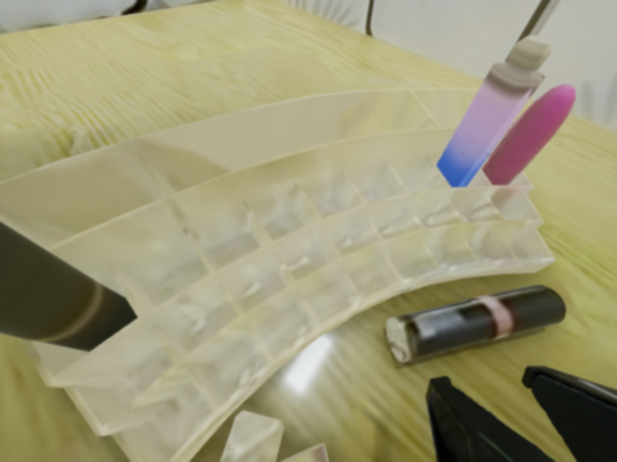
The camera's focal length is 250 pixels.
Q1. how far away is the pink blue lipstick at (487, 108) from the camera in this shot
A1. About 0.107 metres

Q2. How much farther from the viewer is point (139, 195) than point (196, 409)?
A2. About 0.047 metres

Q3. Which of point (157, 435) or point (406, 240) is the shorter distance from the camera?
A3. Point (157, 435)

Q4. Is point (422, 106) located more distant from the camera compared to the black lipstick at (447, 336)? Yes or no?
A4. Yes

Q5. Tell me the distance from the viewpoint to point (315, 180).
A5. About 0.138 metres

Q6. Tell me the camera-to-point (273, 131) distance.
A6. About 0.157 metres

